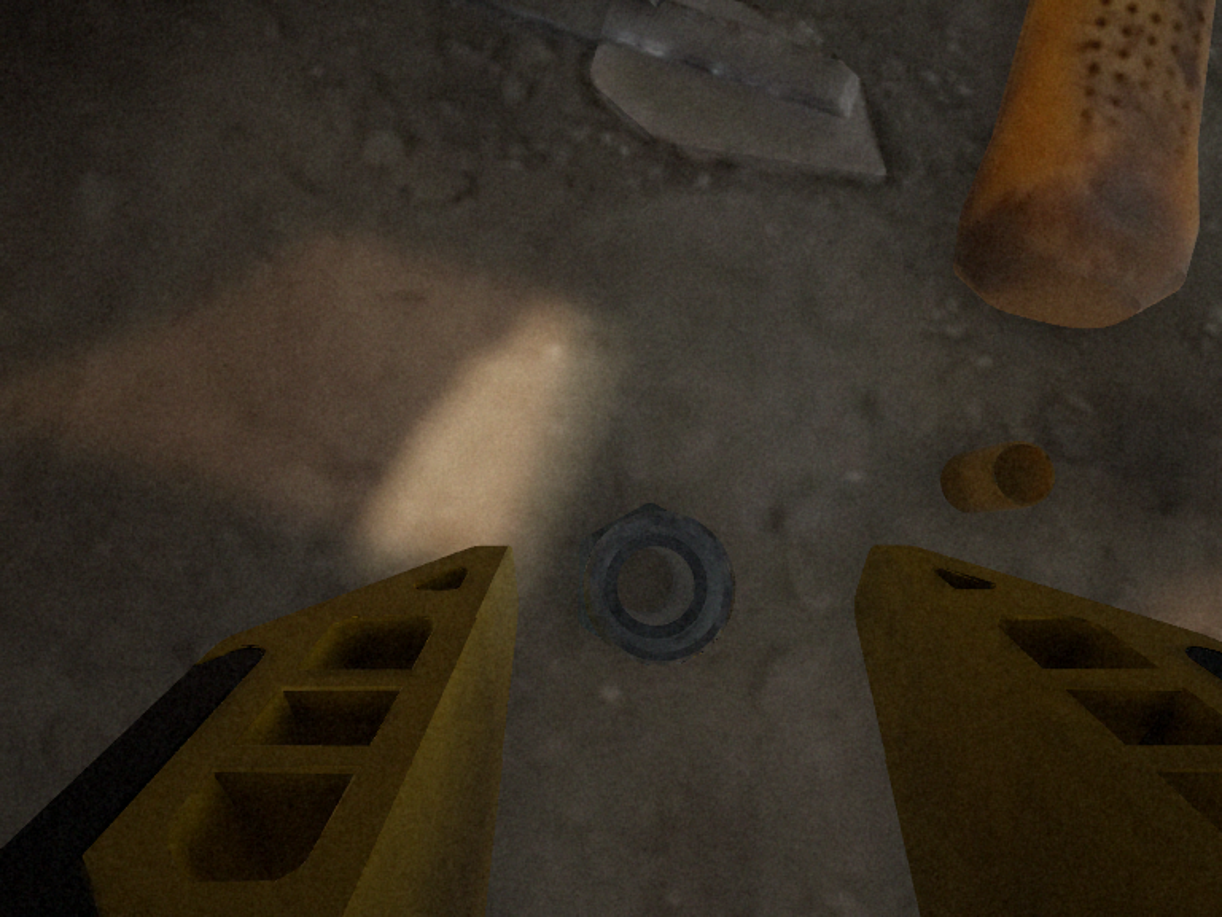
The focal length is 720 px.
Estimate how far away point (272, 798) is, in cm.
5.7
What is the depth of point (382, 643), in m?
0.08
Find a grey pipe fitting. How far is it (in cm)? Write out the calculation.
Pixel: (694, 610)
Edges: (579, 584), (734, 584)
Size in pixels = 734 - 579 = 155 px
Real size ~ 2.3 cm
Depth = focal length * real size / size in pixels = 720 * 2.3 / 155 = 10.7 cm
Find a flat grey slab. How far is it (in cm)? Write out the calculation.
Pixel: (654, 70)
Edges: (593, 57), (868, 100)
Size in pixels = sqrt((868 - 593)**2 + (100 - 57)**2) = 278 px
Real size ~ 5.6 cm
Depth = focal length * real size / size in pixels = 720 * 5.6 / 278 = 14.5 cm
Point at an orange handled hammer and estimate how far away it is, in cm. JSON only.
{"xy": [1042, 214], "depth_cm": 11.6}
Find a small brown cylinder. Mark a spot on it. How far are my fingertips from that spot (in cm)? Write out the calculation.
Where the fingertips would meet: pixel (689, 573), depth ~ 10.2 cm
Small brown cylinder: pixel (1035, 479), depth ~ 12.5 cm
Forward = object depth - fingertip depth = 12.5 - 10.2 = 2.3 cm
Right of the fingertips ~ 6.3 cm
Down from the fingertips ~ -1.3 cm
Total distance = sqrt(forward**2 + right**2 + down**2) = sqrt(2.3**2 + 6.3**2 + (-1.3)**2) = 6.8 cm
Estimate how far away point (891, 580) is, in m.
0.09
